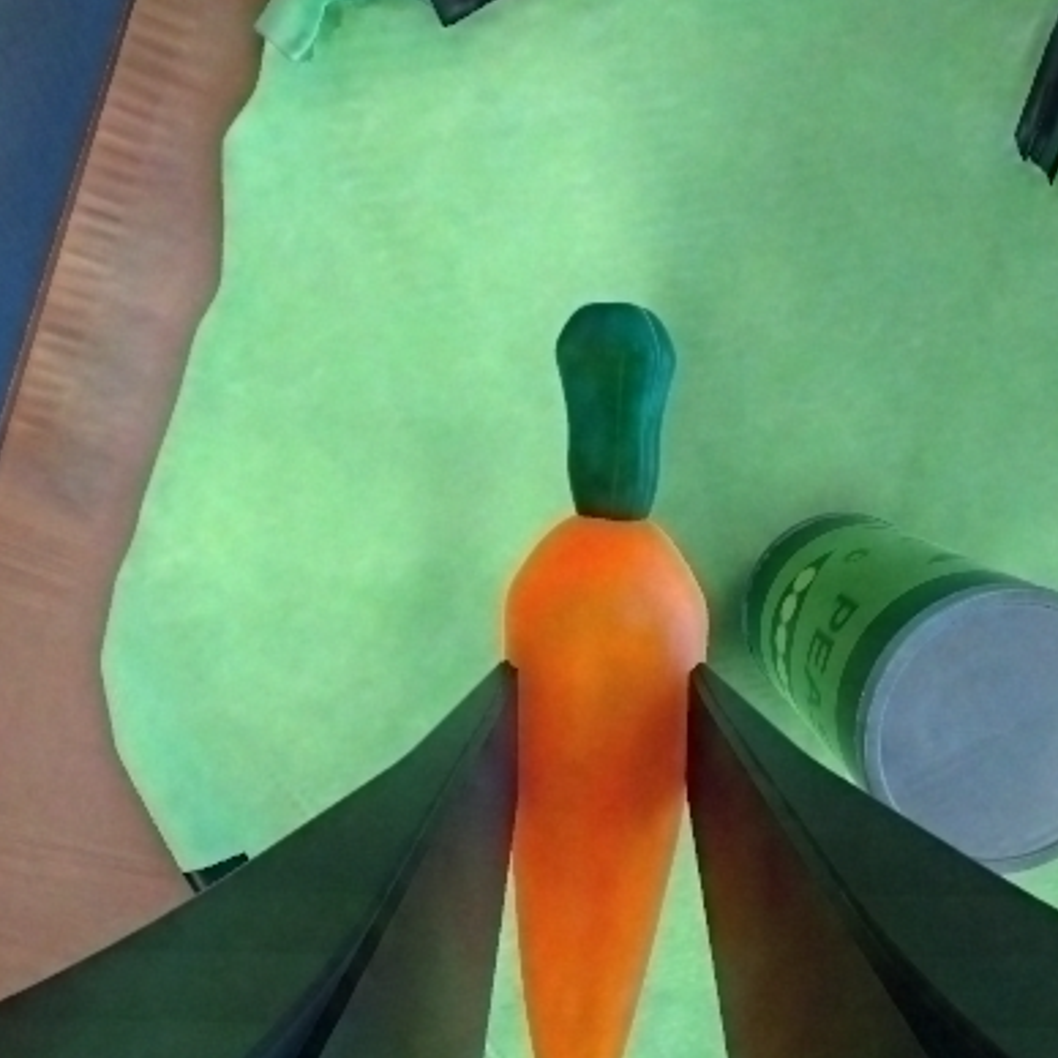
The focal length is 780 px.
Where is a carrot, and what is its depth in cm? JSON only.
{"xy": [617, 680], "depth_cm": 9.8}
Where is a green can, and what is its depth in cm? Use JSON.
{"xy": [895, 620], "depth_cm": 11.6}
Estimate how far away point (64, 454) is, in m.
0.156
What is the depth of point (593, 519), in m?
0.107
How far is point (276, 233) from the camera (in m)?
0.153
